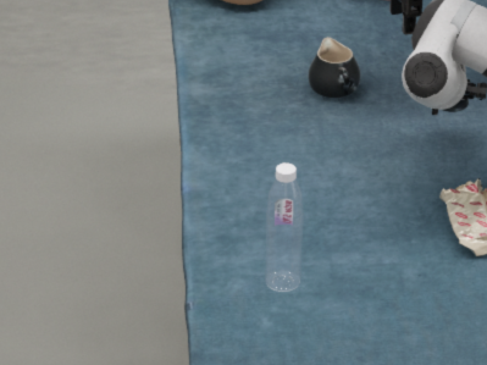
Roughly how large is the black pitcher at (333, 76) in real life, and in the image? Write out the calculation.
Physical span ≈ 9.6 cm
Opposite edges: (324, 96), (348, 47)
Span in the image = √((348 − 324)² + (96 − 47)²) = 55 px
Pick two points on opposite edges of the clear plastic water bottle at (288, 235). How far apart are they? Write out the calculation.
Physical span ≈ 5.6 cm
Opposite edges: (266, 235), (302, 235)
Span in the image = 302 − 266 = 36 px
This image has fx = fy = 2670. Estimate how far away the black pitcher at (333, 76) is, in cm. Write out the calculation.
Distance from the camera = focal length × physical span ÷ span in the image = 2670 × 9.6 ÷ 55 = 466.0 cm
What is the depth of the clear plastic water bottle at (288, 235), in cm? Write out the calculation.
Distance from the camera = focal length × physical span ÷ span in the image = 2670 × 5.6 ÷ 36 = 415.3 cm
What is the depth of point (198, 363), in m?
3.98
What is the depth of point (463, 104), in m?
4.44
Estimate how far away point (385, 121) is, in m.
4.54
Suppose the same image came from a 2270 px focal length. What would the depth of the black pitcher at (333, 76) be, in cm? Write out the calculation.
Distance from the camera = focal length × physical span ÷ span in the image = 2270 × 9.6 ÷ 55 = 396.2 cm
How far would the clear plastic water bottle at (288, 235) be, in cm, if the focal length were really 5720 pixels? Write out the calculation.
Distance from the camera = focal length × physical span ÷ span in the image = 5720 × 5.6 ÷ 36 = 889.8 cm
